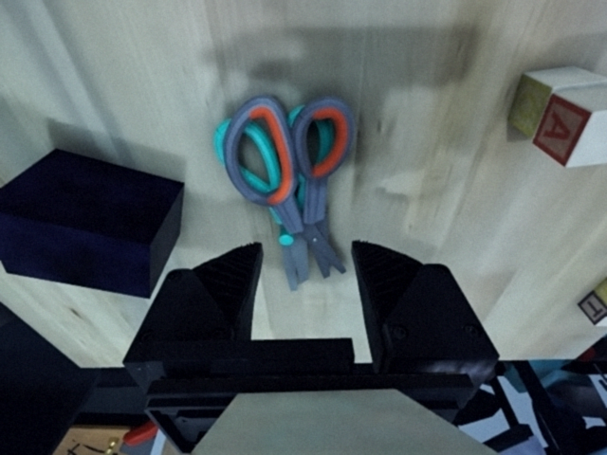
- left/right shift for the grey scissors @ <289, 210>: left 1.3 centimetres
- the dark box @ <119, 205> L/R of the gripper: left
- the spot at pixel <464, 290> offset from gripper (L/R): right 17.9 centimetres
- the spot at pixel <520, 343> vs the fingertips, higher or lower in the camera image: lower
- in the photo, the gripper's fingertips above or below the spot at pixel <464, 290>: above
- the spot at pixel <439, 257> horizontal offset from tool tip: right 13.5 centimetres
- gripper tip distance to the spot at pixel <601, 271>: 33.3 centimetres
